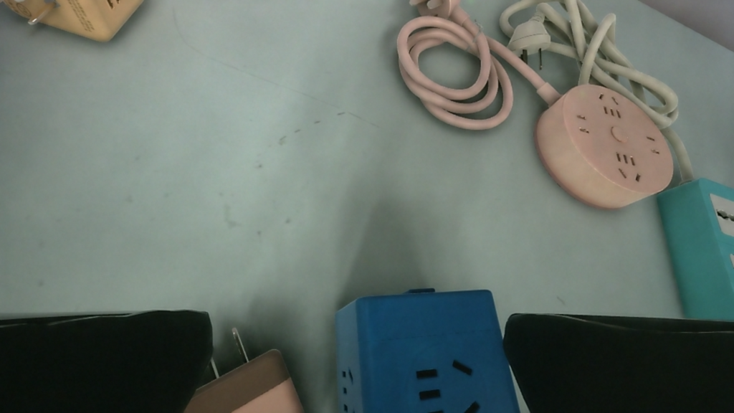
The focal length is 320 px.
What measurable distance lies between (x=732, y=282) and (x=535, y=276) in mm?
132

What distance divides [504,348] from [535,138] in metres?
0.227

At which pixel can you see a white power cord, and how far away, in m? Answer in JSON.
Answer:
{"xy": [684, 172], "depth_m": 0.277}

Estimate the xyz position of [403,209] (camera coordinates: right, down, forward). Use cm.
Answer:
(2.3, 0.2, 20.6)

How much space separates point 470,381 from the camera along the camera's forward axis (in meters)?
0.115

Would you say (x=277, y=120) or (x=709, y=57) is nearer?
(x=277, y=120)

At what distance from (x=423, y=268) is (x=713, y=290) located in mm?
205

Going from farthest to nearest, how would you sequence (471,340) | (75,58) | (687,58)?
(687,58) > (75,58) > (471,340)

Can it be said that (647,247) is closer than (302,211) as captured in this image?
No

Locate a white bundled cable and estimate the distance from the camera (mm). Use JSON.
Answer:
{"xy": [525, 44], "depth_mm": 271}

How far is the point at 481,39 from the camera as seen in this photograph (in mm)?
267

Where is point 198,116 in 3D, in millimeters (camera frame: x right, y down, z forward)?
(-104, -56, 196)

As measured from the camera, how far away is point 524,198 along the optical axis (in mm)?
236

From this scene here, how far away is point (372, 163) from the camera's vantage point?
0.215m

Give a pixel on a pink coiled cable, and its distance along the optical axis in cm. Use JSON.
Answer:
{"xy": [459, 37], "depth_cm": 27.5}

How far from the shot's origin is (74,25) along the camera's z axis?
0.187 metres

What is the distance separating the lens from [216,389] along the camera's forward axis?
0.122 m

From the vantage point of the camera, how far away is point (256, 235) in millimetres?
176

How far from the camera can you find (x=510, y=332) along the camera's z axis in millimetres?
80

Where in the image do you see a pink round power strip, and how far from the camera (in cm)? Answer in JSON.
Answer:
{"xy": [573, 140], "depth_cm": 23.0}

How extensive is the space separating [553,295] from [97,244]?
0.860 ft
